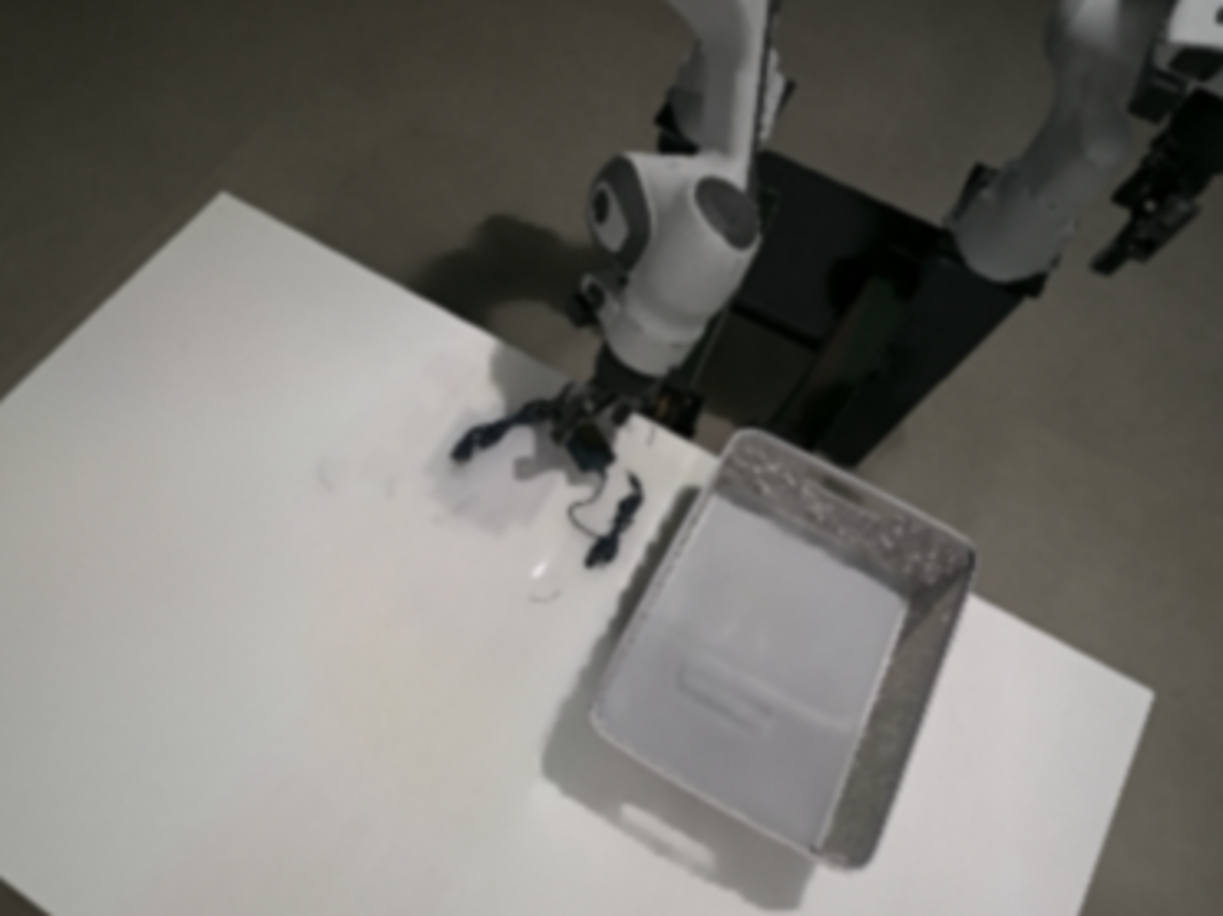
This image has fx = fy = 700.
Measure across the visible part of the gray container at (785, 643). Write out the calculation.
Real size ≈ 30.4 cm
Edges: (652, 578), (928, 716)
Size in pixels = √((928 − 652)² + (716 − 578)²) = 309 px
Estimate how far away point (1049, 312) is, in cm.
193.6
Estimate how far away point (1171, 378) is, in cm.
187.7
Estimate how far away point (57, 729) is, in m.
0.729
